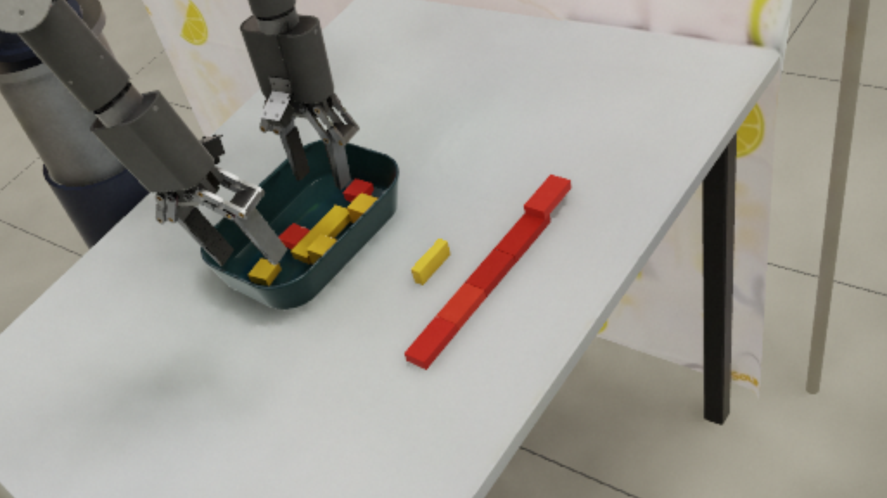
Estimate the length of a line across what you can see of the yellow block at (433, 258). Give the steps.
Actual size ≈ 5.8 cm
Endpoints: (414, 280), (447, 243)
Size in pixels = √((447 - 414)² + (280 - 243)²) = 50 px
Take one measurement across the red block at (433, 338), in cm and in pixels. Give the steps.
Actual size ≈ 6.1 cm
Endpoints: (413, 363), (448, 321)
Size in pixels = √((448 - 413)² + (363 - 321)²) = 55 px
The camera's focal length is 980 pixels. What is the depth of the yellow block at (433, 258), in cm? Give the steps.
Distance = focal length × actual size / size in pixels = 980 × 5.8 / 50 = 113.7 cm
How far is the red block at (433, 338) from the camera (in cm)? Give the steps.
Distance = focal length × actual size / size in pixels = 980 × 6.1 / 55 = 108.7 cm
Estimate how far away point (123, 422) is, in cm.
109.2
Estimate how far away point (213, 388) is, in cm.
109.1
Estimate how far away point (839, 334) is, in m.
1.79
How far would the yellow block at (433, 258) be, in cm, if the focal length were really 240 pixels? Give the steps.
Distance = focal length × actual size / size in pixels = 240 × 5.8 / 50 = 27.8 cm
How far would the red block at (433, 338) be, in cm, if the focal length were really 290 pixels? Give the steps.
Distance = focal length × actual size / size in pixels = 290 × 6.1 / 55 = 32.2 cm
